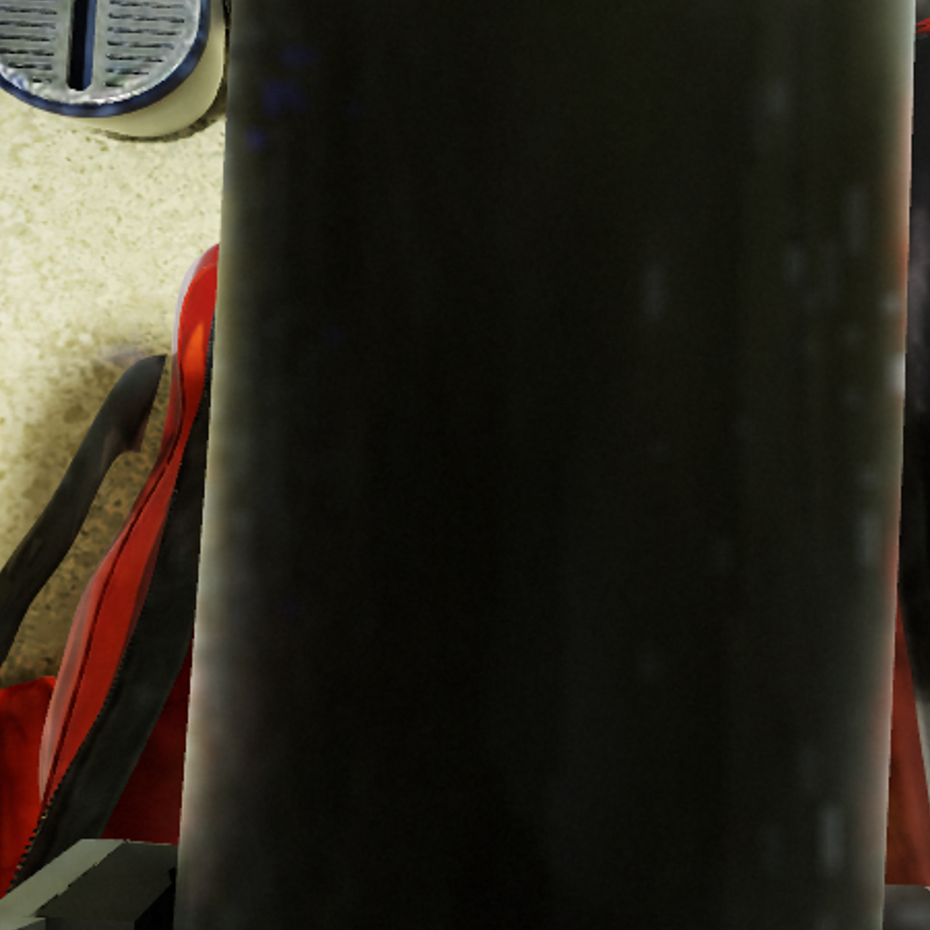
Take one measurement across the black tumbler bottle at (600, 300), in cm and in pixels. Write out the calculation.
Actual span ≈ 5.7 cm
Edges: (217, 279), (906, 318)
Span in pixels = √((906 − 217)² + (318 − 279)²) = 690 px
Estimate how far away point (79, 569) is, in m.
0.290
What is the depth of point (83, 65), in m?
0.281
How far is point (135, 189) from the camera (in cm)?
32.2
